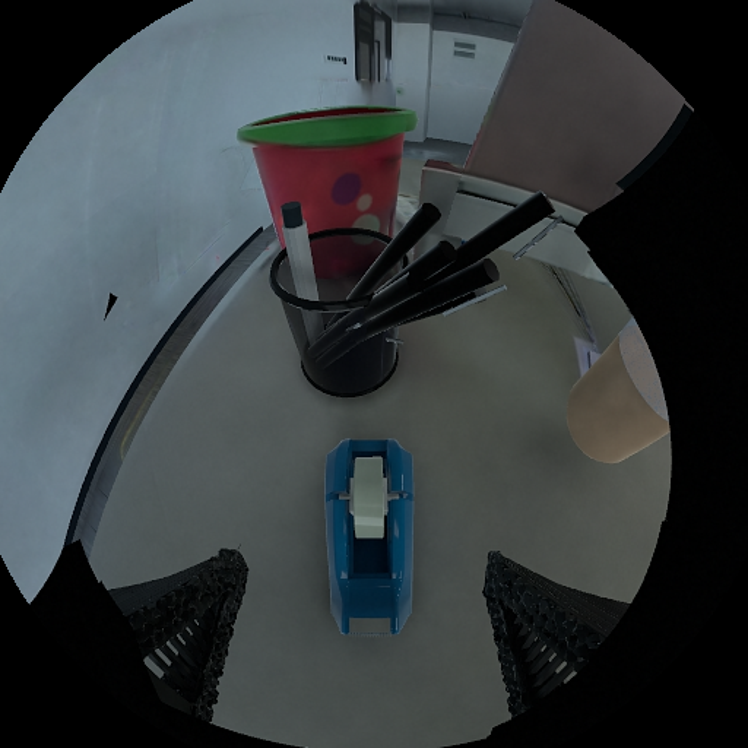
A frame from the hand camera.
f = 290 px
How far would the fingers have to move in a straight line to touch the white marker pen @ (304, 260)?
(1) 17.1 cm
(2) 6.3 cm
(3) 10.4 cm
(1) 17.1 cm
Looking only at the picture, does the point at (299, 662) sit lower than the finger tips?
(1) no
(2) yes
(2) yes
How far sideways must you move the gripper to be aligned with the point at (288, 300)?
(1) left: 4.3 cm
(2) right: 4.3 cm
(1) left: 4.3 cm
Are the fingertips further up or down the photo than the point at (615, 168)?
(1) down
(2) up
(1) down
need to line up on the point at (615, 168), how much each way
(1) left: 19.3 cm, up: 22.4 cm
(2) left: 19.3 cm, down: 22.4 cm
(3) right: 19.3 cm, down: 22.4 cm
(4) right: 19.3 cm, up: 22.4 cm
(4) right: 19.3 cm, up: 22.4 cm
